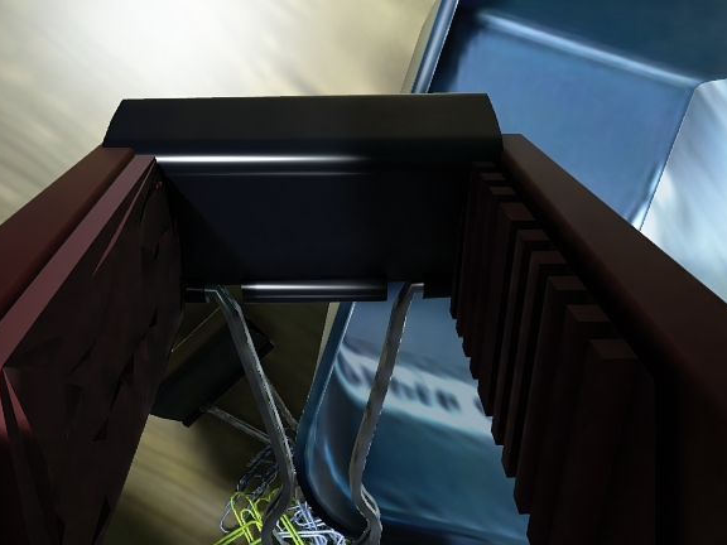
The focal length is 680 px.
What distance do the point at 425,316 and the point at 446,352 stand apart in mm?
14

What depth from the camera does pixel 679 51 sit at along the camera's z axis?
0.185 meters

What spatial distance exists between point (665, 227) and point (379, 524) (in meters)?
0.154

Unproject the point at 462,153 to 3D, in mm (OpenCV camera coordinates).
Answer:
(10, -12, 69)

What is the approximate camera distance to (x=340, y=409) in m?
0.173

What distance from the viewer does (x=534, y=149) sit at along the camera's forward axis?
0.228 ft

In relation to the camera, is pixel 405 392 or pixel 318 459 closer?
pixel 318 459

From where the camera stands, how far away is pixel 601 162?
215 millimetres

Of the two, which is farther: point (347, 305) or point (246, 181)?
point (347, 305)

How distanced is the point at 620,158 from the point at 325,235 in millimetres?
166

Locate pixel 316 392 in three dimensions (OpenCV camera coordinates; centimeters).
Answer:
(-0.9, 2.2, 12.6)

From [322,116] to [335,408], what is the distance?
0.362 feet

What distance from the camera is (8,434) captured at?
0.116 ft

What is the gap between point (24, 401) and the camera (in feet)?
0.120

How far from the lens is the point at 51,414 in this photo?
40 mm

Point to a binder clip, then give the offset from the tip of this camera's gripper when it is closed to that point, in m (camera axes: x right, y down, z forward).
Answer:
(370, 211), offset (0.006, -0.002, -0.004)

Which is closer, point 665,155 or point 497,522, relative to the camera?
point 497,522

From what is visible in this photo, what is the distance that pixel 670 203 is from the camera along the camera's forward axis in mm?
210
